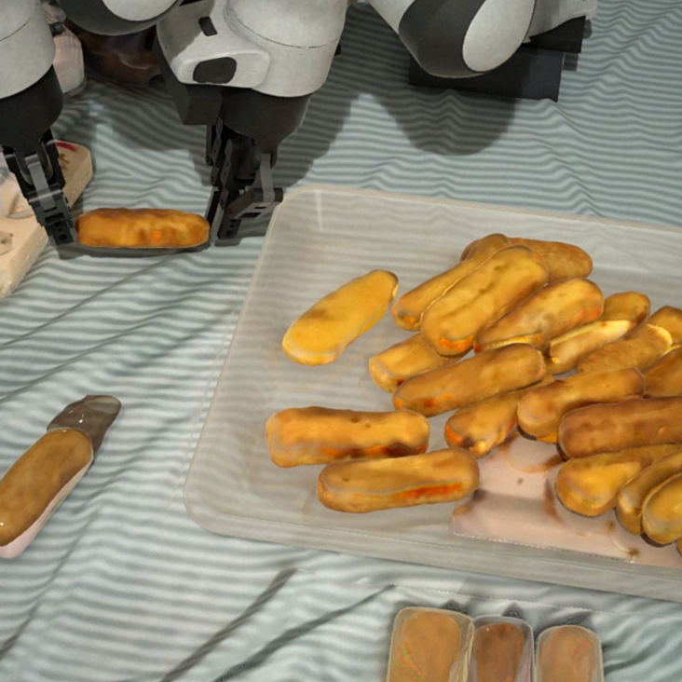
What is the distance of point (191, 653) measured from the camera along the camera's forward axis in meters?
1.102

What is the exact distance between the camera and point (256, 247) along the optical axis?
1396 millimetres

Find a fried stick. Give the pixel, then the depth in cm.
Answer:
(177,230), 134.2 cm

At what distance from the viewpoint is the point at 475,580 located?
1.140 meters

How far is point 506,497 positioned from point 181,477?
23.6 cm

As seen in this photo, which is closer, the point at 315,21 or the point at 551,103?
the point at 315,21

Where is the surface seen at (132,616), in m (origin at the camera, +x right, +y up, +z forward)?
(-0.141, -0.187, 1.125)

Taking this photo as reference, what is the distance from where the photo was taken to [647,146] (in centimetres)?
149.8

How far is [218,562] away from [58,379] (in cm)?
21.1

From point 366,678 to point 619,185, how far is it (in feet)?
1.862

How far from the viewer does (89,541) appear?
45.58 inches

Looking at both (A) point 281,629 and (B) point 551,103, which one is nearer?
(A) point 281,629

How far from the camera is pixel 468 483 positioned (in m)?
1.182

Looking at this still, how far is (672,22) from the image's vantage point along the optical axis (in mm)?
1640

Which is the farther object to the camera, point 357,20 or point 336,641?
point 357,20

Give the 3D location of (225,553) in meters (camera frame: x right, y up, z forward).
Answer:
(-0.081, -0.149, 1.162)

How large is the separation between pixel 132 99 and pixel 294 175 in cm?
18.1

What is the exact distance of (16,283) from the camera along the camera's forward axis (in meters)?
1.354
